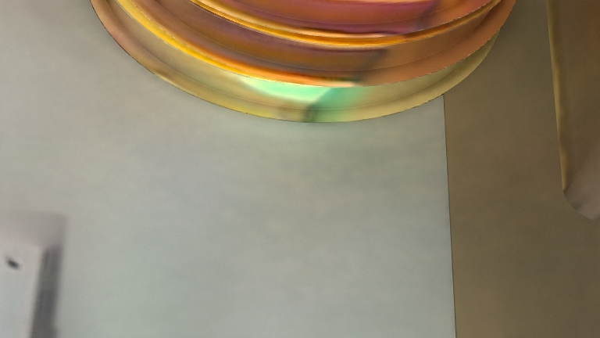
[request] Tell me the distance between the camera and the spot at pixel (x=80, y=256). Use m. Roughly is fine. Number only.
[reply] 0.53
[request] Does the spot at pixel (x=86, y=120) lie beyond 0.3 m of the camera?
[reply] Yes
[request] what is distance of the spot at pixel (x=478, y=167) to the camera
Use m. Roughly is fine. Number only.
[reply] 0.57
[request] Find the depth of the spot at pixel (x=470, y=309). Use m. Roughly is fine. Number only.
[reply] 0.53
